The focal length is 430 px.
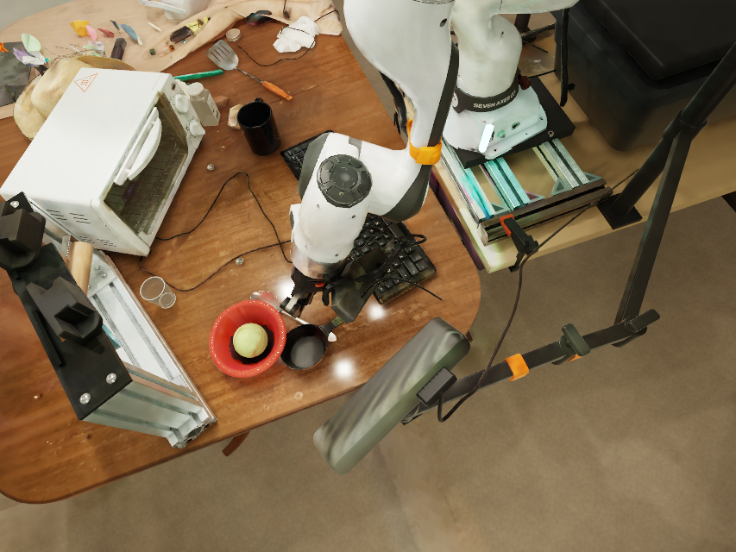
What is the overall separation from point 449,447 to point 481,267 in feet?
2.48

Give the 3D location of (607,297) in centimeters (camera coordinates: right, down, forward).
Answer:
(87.8, 7.8, 163.8)

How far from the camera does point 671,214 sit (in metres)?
1.76

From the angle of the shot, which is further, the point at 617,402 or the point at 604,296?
the point at 604,296

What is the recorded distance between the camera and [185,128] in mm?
981

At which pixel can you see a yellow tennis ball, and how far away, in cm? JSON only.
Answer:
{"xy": [254, 335], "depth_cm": 78.2}

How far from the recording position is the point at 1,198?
3.441 feet

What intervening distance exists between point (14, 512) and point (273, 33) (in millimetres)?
1826

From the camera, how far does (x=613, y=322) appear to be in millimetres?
1596

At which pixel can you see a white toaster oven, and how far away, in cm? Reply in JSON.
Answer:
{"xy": [115, 138], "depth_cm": 82.7}

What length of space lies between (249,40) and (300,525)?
149.8cm

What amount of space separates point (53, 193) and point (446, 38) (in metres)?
0.75

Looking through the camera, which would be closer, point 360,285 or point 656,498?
point 360,285

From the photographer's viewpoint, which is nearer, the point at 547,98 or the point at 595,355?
the point at 547,98

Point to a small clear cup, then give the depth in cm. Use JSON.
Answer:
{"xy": [154, 289], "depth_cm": 87.5}

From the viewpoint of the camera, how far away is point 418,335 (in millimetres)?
425

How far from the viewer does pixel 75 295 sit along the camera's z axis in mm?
567

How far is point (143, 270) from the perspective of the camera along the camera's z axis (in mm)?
920

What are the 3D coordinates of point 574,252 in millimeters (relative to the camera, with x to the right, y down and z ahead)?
(798, -92, 1725)

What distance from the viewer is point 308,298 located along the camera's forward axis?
28.65 inches
